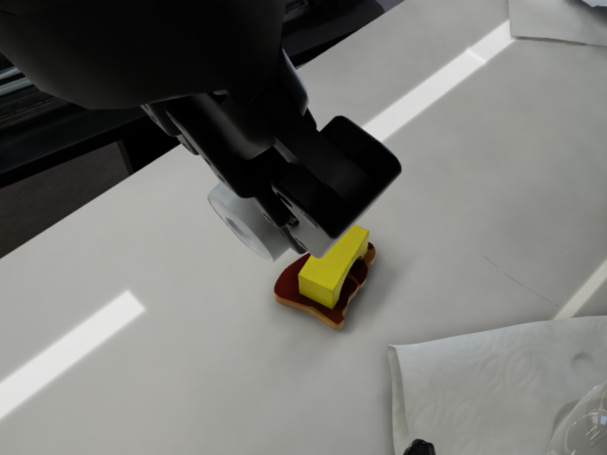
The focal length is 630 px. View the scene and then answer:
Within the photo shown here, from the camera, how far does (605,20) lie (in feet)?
2.257

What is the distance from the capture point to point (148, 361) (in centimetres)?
47.4

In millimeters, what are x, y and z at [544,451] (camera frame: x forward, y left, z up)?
(427, -165, -154)

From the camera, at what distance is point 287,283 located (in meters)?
0.495

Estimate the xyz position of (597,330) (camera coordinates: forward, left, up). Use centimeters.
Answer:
(46.9, -22.2, -7.8)

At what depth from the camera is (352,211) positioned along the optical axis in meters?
0.157

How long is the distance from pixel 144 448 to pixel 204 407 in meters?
0.047

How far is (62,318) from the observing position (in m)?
0.495

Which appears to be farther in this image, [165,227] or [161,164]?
[161,164]

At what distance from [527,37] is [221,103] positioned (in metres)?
0.613

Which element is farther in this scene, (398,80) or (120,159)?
(120,159)

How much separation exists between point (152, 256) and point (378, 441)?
23.3cm

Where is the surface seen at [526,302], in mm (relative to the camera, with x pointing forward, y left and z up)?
(496, -178, -60)

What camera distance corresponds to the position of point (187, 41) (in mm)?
129

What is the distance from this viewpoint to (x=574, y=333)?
1.532ft

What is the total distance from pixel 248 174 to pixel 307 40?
1.864 feet

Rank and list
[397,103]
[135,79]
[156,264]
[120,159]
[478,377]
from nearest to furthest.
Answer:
[135,79] → [478,377] → [156,264] → [397,103] → [120,159]

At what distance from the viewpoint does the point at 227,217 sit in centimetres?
25.8

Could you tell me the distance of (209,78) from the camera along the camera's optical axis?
14.0 cm

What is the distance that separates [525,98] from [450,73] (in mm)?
79

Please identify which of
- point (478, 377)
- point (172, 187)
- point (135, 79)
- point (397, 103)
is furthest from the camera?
point (397, 103)

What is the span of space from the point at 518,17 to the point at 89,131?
18.70 inches

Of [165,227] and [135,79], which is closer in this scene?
[135,79]
